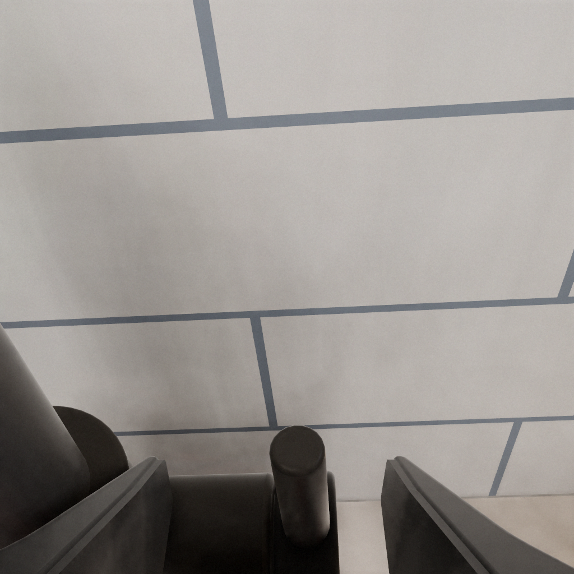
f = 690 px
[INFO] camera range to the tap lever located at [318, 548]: 0.11 meters.
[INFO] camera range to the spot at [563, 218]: 0.10 meters.
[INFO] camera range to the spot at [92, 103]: 0.08 meters.
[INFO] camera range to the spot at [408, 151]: 0.09 meters.
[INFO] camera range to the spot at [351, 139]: 0.09 meters.
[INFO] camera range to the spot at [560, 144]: 0.09 meters.
